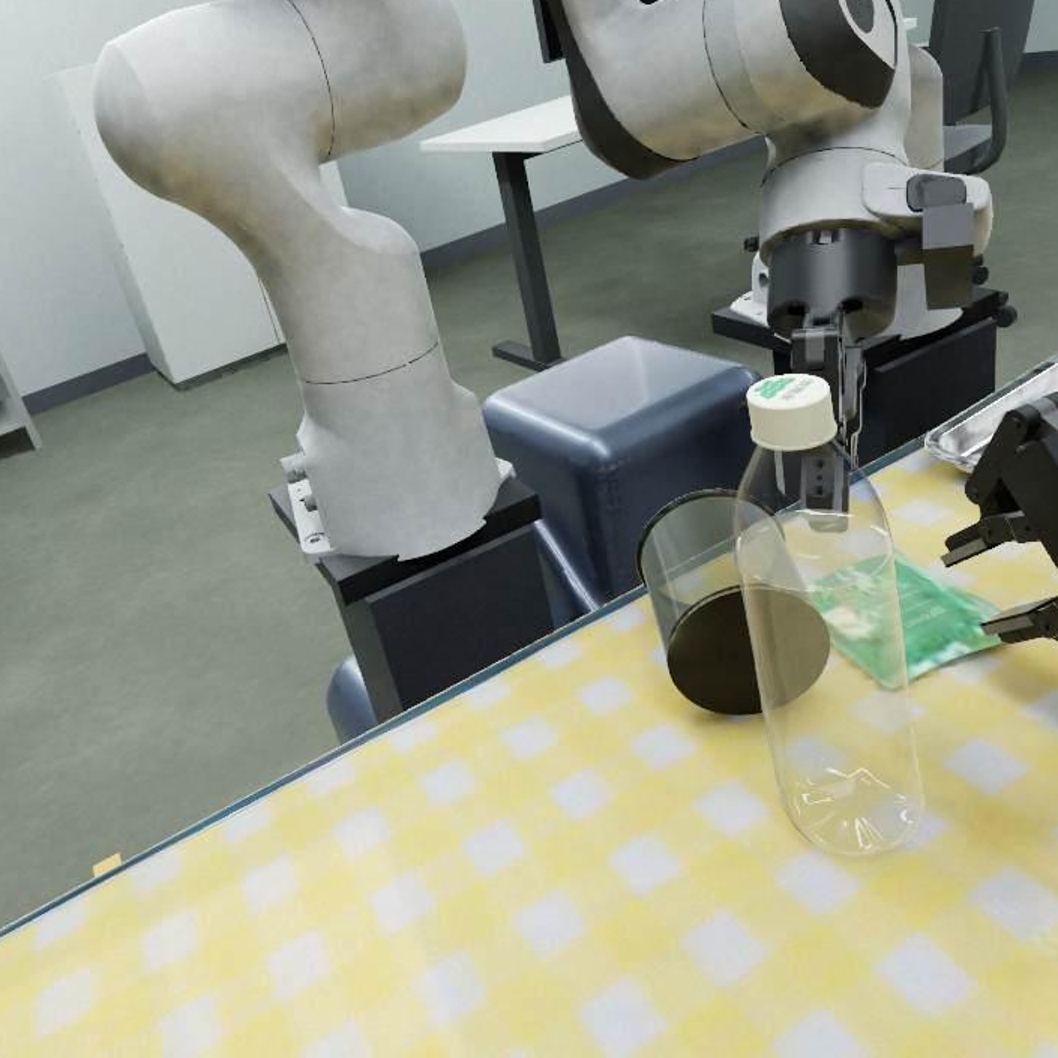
**Find the true width of the clear bottle at pixel x=865, y=784. Give it in mm.**
58 mm

**Give the depth of the clear bottle at pixel x=865, y=784 relative to the camera. Give it in mm.**
398 mm

